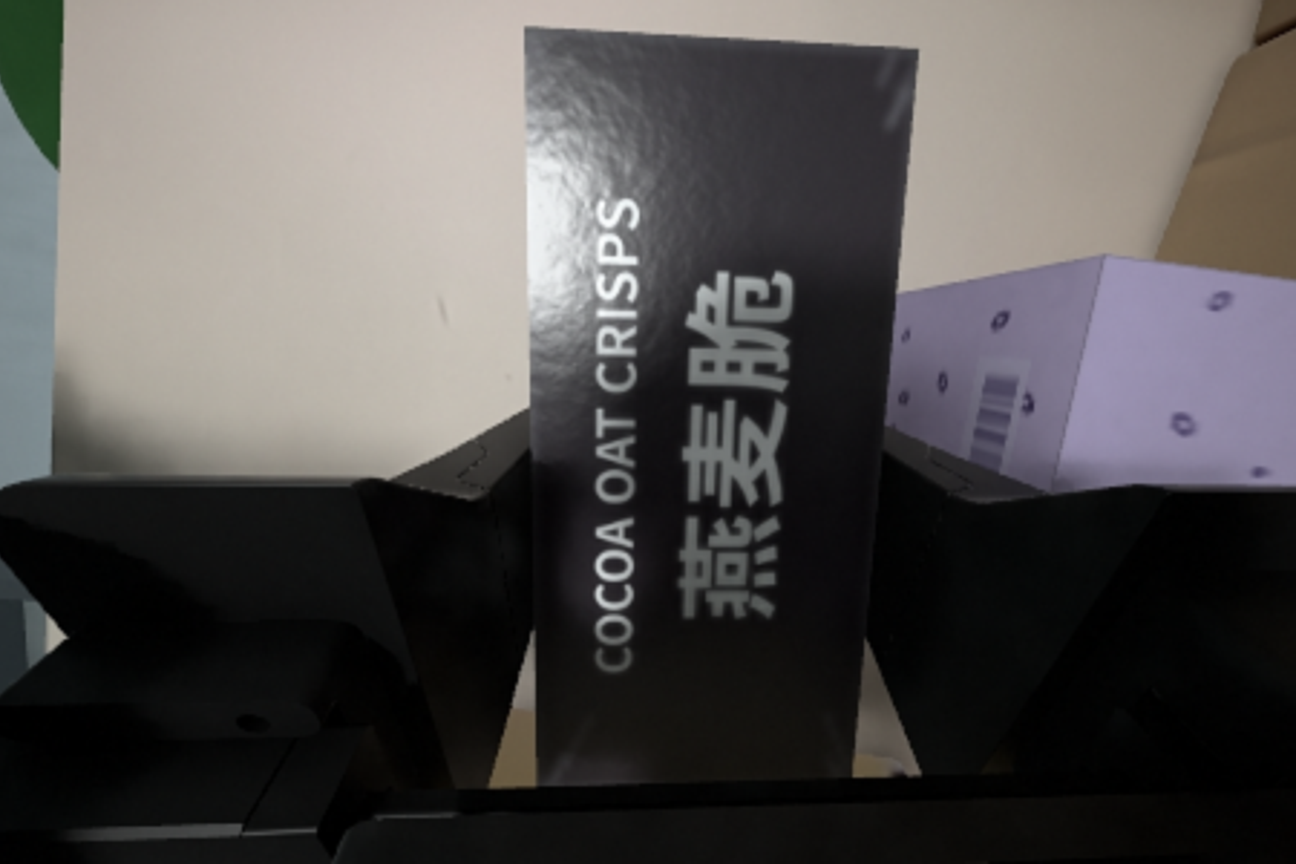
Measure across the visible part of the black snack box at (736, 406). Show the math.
Physical size ≈ 5.6 cm
Edge pixels: (529, 406), (886, 406)
Size in the image = 886 - 529 = 357 px
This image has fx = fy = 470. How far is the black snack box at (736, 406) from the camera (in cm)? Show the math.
Distance from the camera = focal length · physical size / size in the image = 470 · 5.6 / 357 = 7.4 cm
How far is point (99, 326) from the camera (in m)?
0.215
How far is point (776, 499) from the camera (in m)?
0.076
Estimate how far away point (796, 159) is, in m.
0.069
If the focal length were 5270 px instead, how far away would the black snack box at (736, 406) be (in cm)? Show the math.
Distance from the camera = focal length · physical size / size in the image = 5270 · 5.6 / 357 = 82.7 cm
